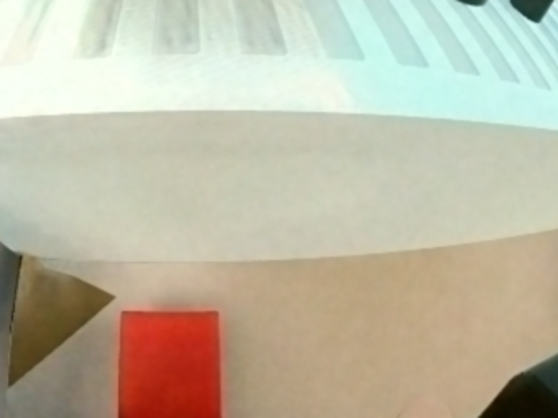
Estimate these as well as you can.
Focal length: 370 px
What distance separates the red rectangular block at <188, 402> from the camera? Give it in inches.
3.7 inches
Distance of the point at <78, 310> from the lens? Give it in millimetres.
122 millimetres
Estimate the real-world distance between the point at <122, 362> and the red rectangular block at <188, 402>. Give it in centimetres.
2.2 centimetres
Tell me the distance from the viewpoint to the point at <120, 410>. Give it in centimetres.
8.7 centimetres
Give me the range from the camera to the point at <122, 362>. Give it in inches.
3.7 inches
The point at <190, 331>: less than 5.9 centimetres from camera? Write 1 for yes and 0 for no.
0
